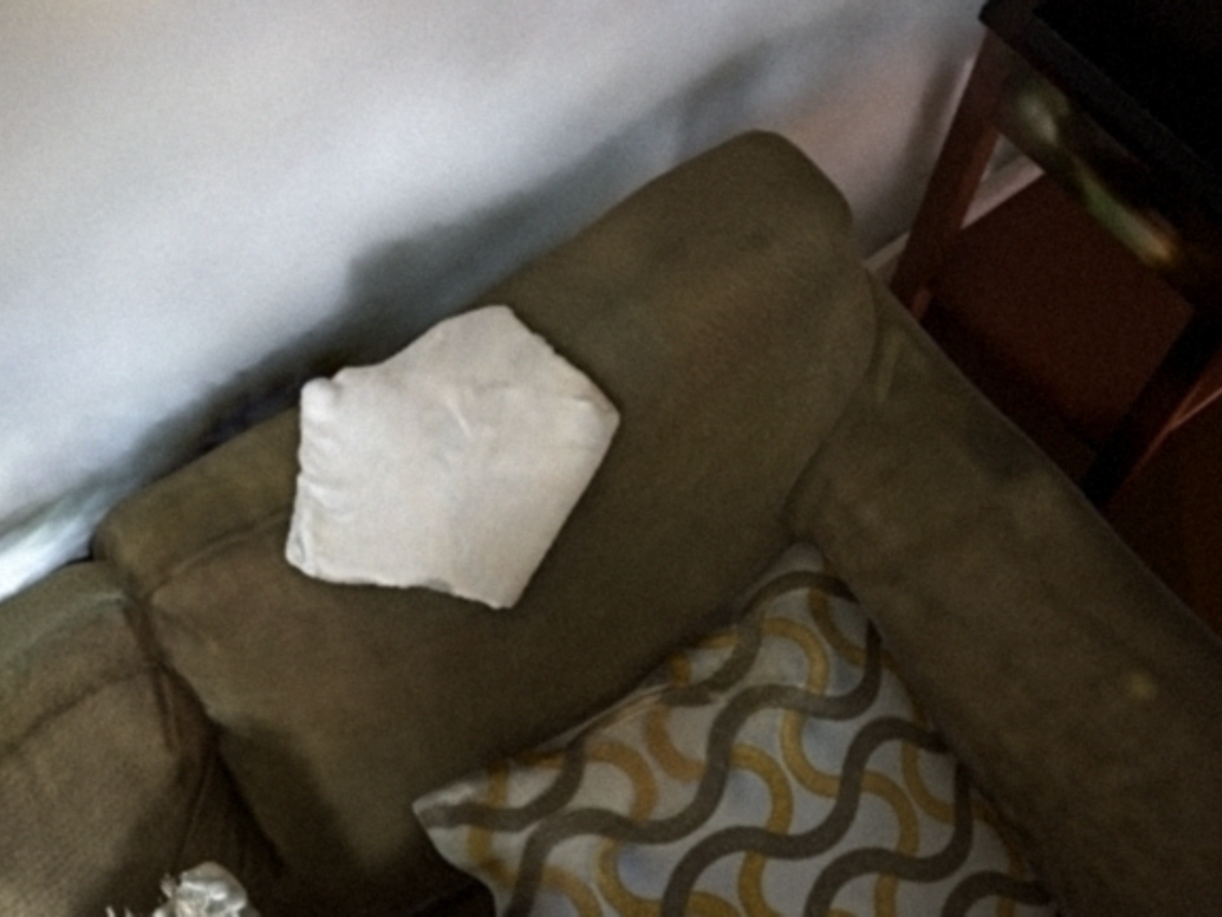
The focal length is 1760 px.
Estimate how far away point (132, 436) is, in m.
1.515
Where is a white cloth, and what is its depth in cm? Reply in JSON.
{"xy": [448, 442], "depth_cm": 140.3}
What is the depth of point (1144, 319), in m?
2.267
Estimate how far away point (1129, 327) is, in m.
2.262
